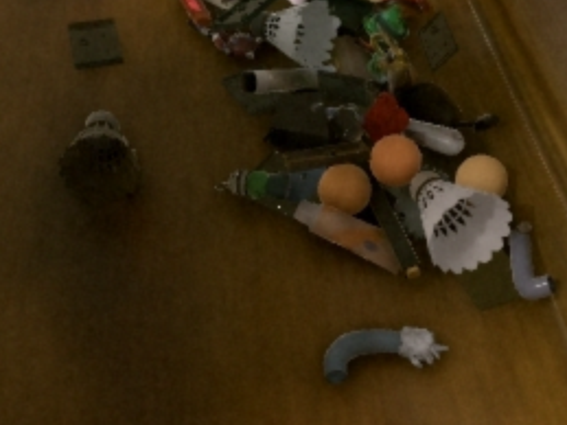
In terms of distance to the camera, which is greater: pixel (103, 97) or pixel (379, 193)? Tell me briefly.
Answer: Pixel (103, 97) is more distant.
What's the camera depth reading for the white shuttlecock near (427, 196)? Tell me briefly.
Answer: Maybe 53.4cm.
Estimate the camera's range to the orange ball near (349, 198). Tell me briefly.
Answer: 54.8cm, roughly.
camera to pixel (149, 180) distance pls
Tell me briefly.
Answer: I'd say 60.1cm.
